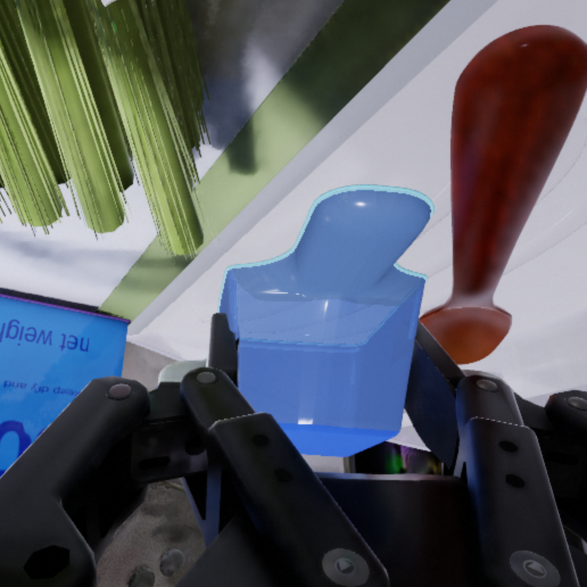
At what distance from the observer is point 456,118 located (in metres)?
0.111

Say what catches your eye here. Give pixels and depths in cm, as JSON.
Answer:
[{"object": "blue scoop", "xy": [305, 325], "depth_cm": 14.9}]

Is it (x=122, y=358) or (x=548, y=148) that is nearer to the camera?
(x=548, y=148)

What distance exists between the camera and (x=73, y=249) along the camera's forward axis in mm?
165

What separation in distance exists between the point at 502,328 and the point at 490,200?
0.093 metres

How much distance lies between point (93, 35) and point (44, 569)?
73 millimetres

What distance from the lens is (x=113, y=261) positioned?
17.3 cm

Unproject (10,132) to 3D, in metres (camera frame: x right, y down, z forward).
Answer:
(-0.038, -0.022, 0.070)

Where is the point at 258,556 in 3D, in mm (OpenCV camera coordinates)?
(-5, 39, 81)

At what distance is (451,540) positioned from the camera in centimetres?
8.8

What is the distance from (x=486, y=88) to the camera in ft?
0.334

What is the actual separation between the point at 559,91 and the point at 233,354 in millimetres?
89

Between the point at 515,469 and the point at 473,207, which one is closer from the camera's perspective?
the point at 515,469

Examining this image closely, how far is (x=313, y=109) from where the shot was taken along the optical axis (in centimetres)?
11.1

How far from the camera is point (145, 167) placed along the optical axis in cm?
7.2

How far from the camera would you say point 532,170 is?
0.121m

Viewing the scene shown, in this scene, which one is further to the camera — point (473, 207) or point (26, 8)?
point (473, 207)

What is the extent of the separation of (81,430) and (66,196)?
0.068 m
